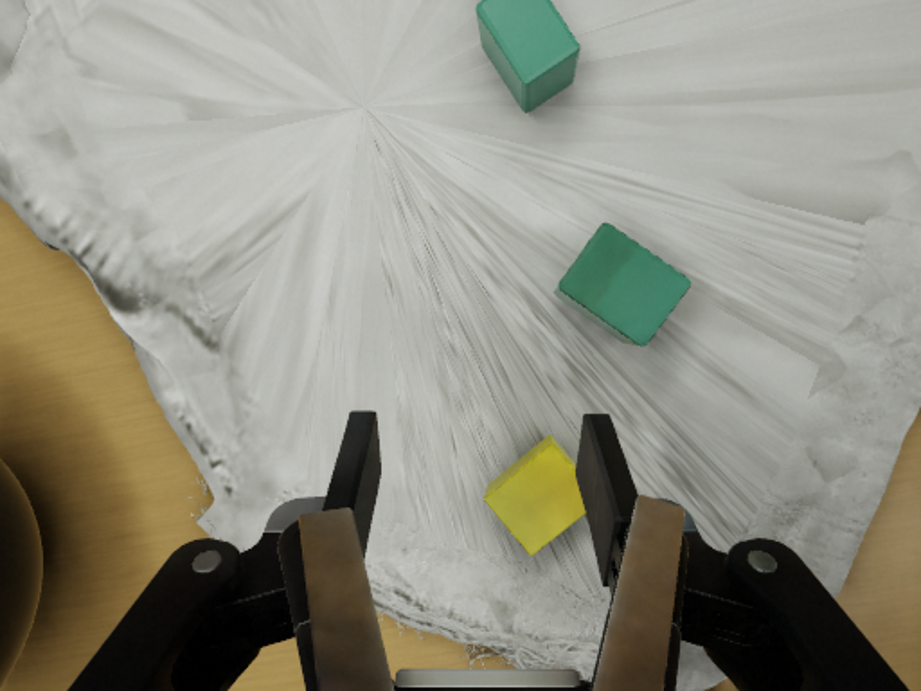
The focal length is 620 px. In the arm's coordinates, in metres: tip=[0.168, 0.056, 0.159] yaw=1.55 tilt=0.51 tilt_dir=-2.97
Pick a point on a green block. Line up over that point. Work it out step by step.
Green block: pixel (616, 276)
Going straight down, the gripper lands at: (493, 395)
Error right in the picture ≈ 0.044 m
Error up in the picture ≈ 0.047 m
Picture right, in the arm's axes = (cos(yaw), sin(yaw)) = (cos(1.55), sin(1.55)) = (0.021, 1.000)
Picture up, in the arm's axes = (-sin(yaw), cos(yaw)) = (-1.000, 0.021)
Move = error right × picture right + error up × picture up = 0.044 × (0.021, 1.000) + 0.047 × (-1.000, 0.021) = (-0.046, 0.045) m
New position = tip + move = (0.168, 0.056) + (-0.046, 0.045) = (0.122, 0.101) m
Distance to move = √((-0.046)² + 0.045²) = 0.064 m
Lined up before moving (within 0.02 m)? 0.064 ≥ 0.02, so no
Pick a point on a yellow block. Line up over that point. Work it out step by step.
Yellow block: pixel (545, 493)
Going straight down, the gripper lands at: (493, 395)
Error right in the picture ≈ 0.022 m
Error up in the picture ≈ -0.037 m
Picture right, in the arm's axes = (cos(yaw), sin(yaw)) = (cos(1.55), sin(1.55)) = (0.021, 1.000)
Picture up, in the arm's axes = (-sin(yaw), cos(yaw)) = (-1.000, 0.021)
Move = error right × picture right + error up × picture up = 0.022 × (0.021, 1.000) + (-0.037) × (-1.000, 0.021) = (0.037, 0.021) m
New position = tip + move = (0.168, 0.056) + (0.037, 0.021) = (0.205, 0.077) m
Distance to move = √(0.037² + 0.021²) = 0.043 m
Lined up before moving (within 0.02 m)? 0.043 ≥ 0.02, so no
